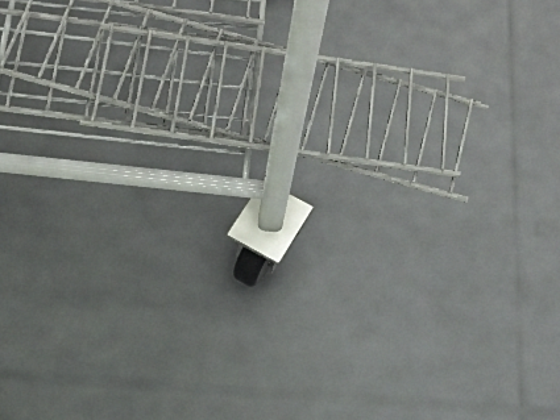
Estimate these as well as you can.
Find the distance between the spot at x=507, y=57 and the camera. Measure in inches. 40.5
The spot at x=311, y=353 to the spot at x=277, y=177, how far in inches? 6.0
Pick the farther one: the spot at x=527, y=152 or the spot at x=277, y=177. spot at x=527, y=152
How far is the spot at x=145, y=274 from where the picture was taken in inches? 36.4
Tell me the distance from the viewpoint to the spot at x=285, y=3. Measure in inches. 40.6
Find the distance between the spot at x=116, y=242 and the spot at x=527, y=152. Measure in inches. 12.3
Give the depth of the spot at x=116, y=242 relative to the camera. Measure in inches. 36.7
